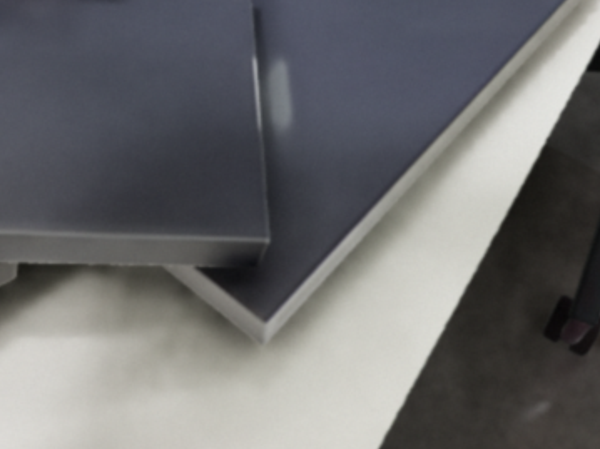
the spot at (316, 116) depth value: 0.30 m
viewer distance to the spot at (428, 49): 0.31 m
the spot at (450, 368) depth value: 1.04 m
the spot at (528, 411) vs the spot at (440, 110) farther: The spot at (528, 411)
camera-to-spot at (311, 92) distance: 0.30 m
